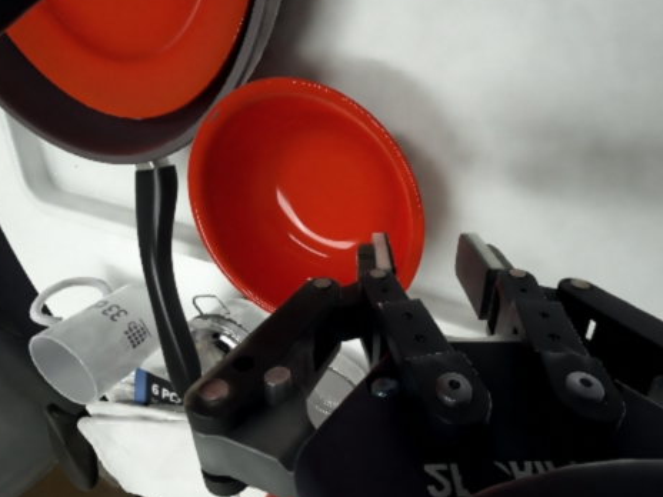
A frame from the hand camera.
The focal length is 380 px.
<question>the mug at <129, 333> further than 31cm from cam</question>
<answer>yes</answer>
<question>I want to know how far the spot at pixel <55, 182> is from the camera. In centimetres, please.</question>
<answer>approximately 41.1cm</answer>
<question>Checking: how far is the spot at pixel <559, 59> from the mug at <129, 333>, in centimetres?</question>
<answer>approximately 42.1cm</answer>
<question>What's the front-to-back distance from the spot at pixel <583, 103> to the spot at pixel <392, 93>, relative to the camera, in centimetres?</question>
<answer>approximately 4.2cm</answer>
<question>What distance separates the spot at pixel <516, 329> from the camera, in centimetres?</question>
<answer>approximately 10.0cm</answer>
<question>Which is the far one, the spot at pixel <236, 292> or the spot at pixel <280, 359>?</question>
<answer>the spot at pixel <236, 292></answer>
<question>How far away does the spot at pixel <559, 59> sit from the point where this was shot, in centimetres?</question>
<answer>approximately 19.3cm</answer>
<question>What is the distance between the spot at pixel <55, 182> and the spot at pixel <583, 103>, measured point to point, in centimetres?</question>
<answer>approximately 47.0cm</answer>
